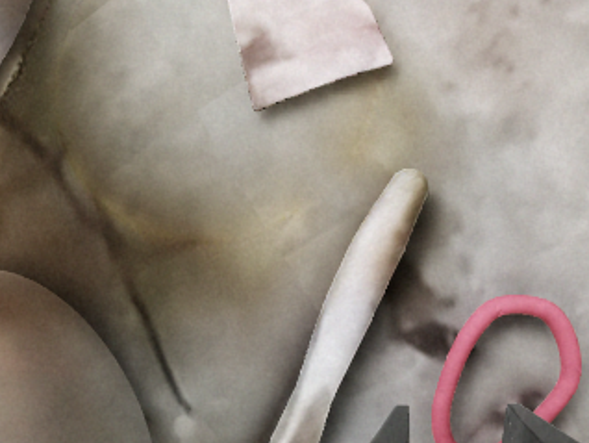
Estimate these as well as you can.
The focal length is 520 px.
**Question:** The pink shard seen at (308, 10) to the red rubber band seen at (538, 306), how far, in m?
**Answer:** They're about 0.094 m apart.

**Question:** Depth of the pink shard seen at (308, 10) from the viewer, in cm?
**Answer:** Maybe 12.4 cm.

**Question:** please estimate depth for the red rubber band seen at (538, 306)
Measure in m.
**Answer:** About 0.114 m.

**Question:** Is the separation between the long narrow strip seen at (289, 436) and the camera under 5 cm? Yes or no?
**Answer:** No.

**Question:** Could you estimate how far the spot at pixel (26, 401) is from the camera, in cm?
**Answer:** It's roughly 9.2 cm from the lens.

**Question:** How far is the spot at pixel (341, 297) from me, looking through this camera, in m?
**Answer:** Roughly 0.121 m from the viewpoint.

